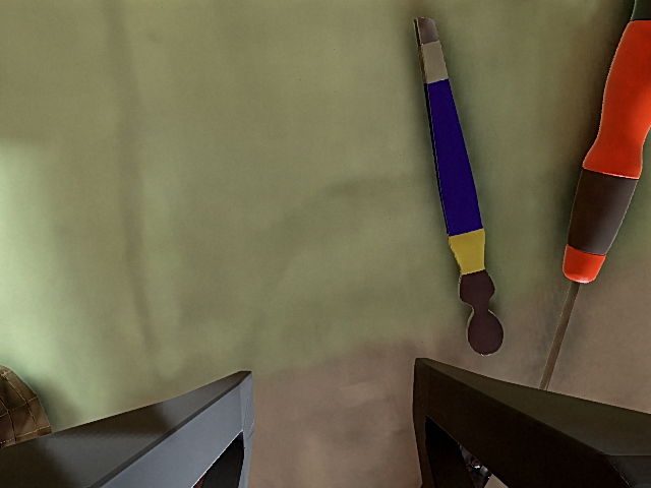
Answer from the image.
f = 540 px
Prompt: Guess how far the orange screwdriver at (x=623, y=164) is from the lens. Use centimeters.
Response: 14.4 centimetres.

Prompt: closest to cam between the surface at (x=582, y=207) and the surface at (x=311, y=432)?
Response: The surface at (x=582, y=207).

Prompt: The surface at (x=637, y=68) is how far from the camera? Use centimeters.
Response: 13.8 centimetres.

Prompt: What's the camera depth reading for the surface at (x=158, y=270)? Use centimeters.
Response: 16.8 centimetres.

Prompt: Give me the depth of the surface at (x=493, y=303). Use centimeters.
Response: 17.1 centimetres.

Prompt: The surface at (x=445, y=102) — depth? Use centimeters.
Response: 14.7 centimetres.

